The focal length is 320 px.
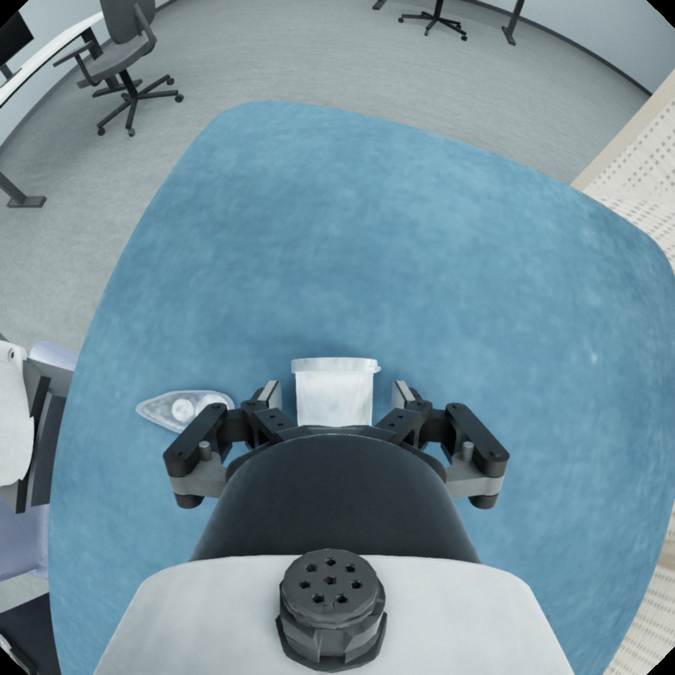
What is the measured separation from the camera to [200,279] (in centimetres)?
25.5

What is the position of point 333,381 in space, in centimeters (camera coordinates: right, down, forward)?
(-0.2, 2.6, 18.0)

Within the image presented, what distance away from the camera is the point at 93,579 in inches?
6.93

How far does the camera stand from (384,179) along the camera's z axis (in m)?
0.284

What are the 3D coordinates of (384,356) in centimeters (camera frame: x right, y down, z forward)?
(3.6, 1.4, 23.8)

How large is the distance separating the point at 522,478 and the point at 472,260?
0.639ft

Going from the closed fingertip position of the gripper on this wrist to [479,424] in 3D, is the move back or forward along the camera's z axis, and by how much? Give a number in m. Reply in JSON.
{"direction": "back", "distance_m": 0.075}

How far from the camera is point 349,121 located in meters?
0.311

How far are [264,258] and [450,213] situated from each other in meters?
0.179

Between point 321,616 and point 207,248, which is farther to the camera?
point 207,248

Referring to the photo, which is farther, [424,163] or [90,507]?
[424,163]

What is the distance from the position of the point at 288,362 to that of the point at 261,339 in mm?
29

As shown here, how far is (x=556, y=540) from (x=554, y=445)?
0.092 meters

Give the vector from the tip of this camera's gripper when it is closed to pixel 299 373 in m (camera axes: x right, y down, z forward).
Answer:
(-0.023, -0.016, -0.016)

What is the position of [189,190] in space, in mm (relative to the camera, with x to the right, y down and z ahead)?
(-156, -156, 283)

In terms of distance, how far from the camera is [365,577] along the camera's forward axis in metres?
0.021

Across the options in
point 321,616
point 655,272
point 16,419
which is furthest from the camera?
point 655,272

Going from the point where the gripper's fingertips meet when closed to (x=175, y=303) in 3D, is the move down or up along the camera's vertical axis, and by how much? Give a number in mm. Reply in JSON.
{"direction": "up", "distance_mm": 67}

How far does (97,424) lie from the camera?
0.219 meters

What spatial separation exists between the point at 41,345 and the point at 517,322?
103.9 centimetres

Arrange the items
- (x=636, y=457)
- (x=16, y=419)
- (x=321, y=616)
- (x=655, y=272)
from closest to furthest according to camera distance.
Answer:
(x=321, y=616) < (x=16, y=419) < (x=636, y=457) < (x=655, y=272)

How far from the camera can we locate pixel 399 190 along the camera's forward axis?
0.922 feet

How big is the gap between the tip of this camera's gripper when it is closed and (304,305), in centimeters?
7.9

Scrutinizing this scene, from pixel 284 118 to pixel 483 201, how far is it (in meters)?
0.250

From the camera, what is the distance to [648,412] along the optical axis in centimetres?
22.1

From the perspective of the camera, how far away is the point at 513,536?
7.76 inches

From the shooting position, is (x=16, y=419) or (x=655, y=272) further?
(x=655, y=272)
